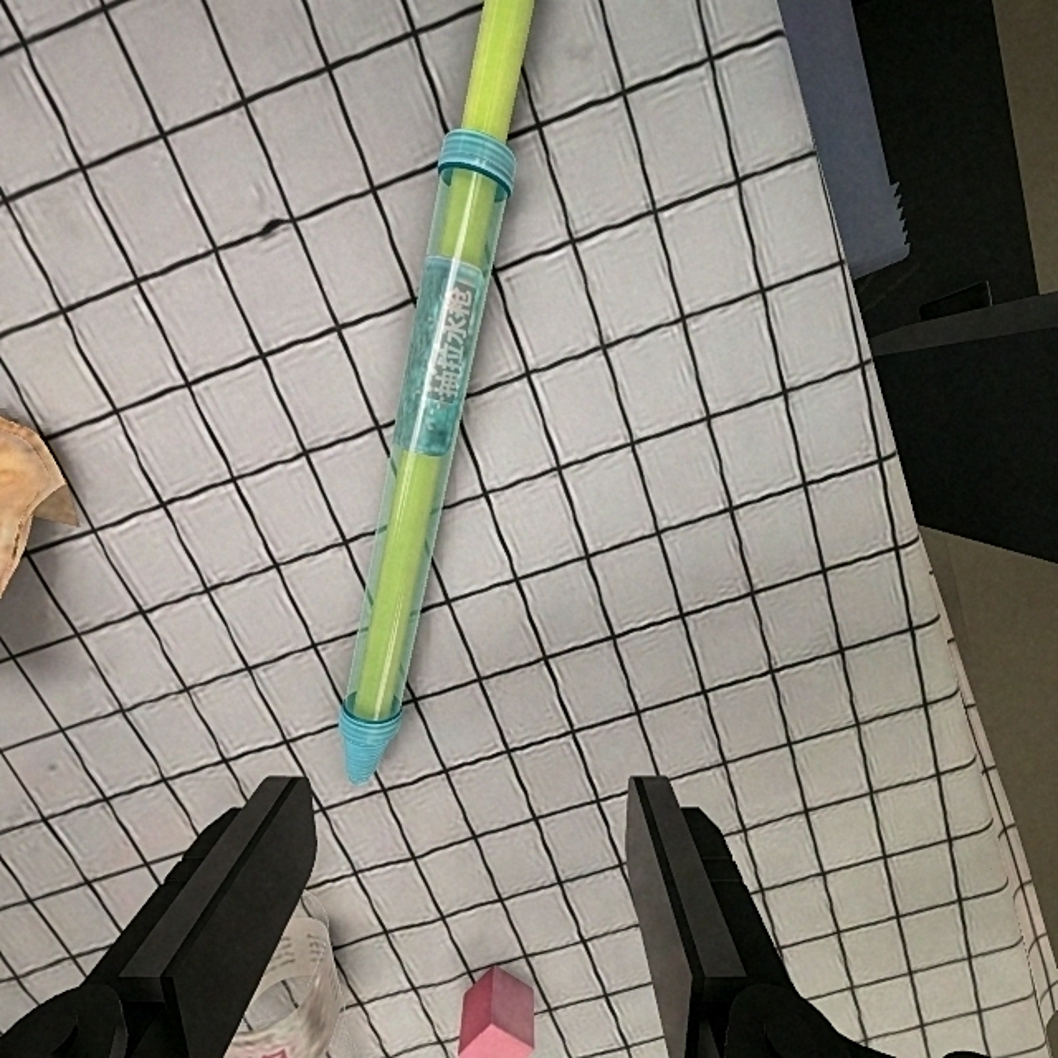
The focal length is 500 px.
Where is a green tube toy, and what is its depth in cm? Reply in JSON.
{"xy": [412, 508], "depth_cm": 22.2}
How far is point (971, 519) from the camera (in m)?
0.35
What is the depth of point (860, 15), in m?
0.67
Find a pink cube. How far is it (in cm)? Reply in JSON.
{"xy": [485, 1024], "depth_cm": 29.0}
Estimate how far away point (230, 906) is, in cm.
7.2
